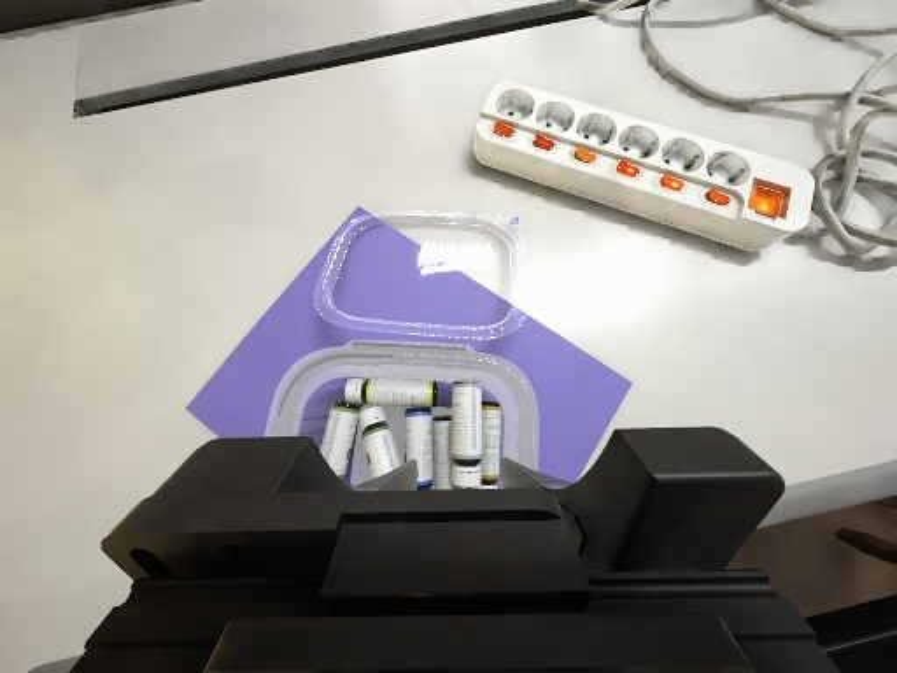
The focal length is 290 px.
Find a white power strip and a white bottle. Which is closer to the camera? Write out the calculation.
White power strip: pixel (573, 162), depth ≈ 28.2 cm
White bottle: pixel (491, 419), depth ≈ 23.8 cm
Comparison: 23.8 < 28.2
Answer: white bottle
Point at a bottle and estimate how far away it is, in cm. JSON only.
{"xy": [465, 391], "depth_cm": 22.8}
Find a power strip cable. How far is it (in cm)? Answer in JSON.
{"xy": [820, 204], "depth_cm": 27.6}
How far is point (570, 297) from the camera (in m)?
0.288
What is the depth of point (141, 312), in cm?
29.7
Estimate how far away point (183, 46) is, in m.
0.376
